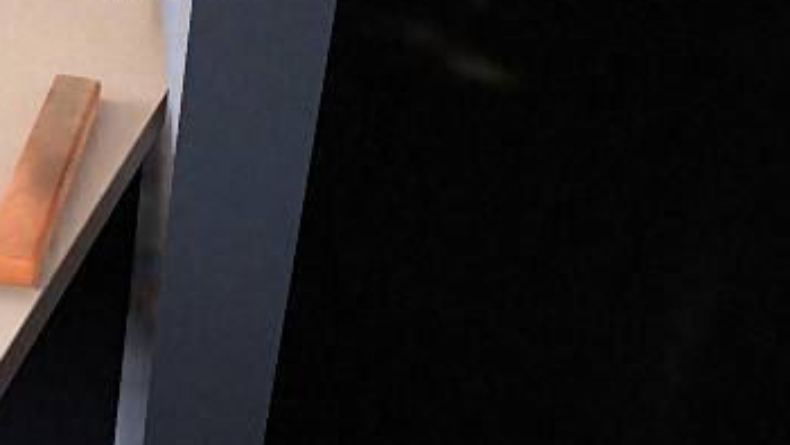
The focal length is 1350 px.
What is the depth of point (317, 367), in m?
0.96
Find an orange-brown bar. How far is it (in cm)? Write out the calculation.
Pixel: (7, 254)
Opposite edges: (14, 171), (67, 191)
Span in pixels = √((67 − 14)² + (191 − 171)²) = 57 px
True span ≈ 2.2 cm
Depth = focal length × true span / span in pixels = 1350 × 2.2 / 57 = 52.1 cm
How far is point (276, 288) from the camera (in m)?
0.70
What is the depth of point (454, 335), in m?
0.93
